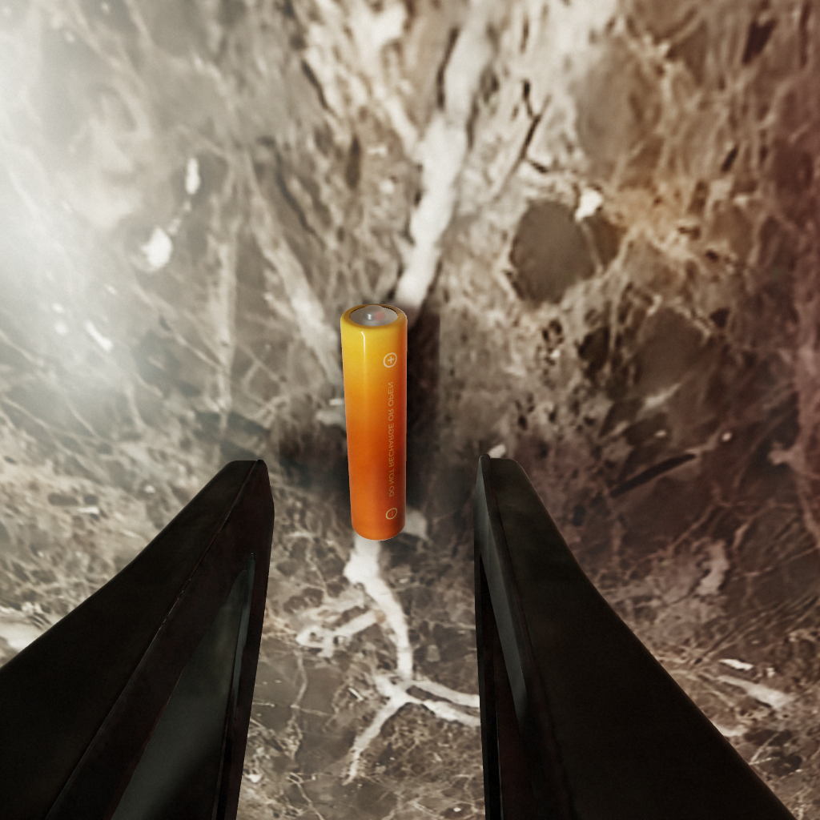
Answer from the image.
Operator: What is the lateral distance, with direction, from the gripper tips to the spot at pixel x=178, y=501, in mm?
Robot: left 38 millimeters
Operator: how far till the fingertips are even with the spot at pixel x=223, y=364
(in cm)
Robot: 1.3 centimeters
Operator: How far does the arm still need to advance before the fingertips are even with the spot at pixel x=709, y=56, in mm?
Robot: 20 millimeters
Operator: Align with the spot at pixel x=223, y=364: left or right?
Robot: left
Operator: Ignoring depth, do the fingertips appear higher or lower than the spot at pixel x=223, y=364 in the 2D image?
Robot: lower
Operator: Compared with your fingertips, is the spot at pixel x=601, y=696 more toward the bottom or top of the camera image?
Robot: bottom
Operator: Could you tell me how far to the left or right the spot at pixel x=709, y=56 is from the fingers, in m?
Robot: right 0.047 meters
